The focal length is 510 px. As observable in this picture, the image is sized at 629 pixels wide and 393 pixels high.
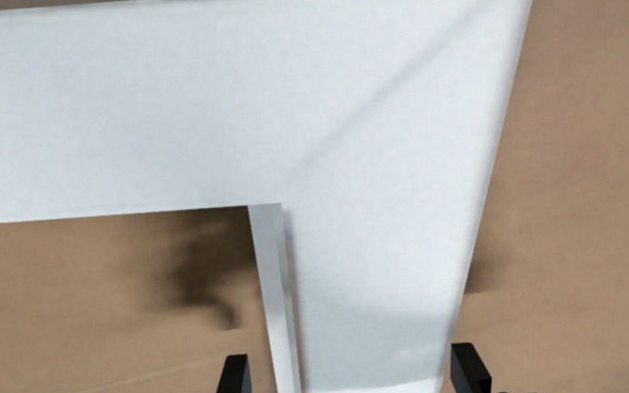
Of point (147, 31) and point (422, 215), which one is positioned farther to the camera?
point (422, 215)

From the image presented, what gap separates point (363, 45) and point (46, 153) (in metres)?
0.062

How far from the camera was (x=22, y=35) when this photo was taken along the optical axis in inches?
3.19

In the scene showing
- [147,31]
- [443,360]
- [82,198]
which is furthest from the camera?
[443,360]

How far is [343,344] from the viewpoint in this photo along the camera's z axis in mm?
139

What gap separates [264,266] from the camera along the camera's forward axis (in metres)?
0.150

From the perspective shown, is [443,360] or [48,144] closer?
[48,144]

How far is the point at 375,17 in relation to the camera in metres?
0.081

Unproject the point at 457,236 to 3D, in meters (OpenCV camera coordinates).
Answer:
(0.032, 0.009, 0.113)

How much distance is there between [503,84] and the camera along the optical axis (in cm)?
8.9

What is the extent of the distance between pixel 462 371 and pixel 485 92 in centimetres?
10.7

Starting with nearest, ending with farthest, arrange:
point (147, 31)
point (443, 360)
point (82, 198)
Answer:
point (147, 31)
point (82, 198)
point (443, 360)

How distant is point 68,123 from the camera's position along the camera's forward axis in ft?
0.301

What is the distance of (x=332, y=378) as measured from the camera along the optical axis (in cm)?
14.9

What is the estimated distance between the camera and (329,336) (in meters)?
0.136

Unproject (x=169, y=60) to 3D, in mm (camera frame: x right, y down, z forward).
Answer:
(-24, -22, 84)

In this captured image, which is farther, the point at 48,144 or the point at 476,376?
the point at 476,376

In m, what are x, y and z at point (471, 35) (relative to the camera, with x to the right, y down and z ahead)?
(0.026, -0.026, 0.083)

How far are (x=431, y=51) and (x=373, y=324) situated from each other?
2.98 inches

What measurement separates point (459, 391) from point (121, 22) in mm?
151

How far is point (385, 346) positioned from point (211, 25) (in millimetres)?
97

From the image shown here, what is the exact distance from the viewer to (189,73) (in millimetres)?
86

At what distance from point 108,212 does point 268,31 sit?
0.052 meters
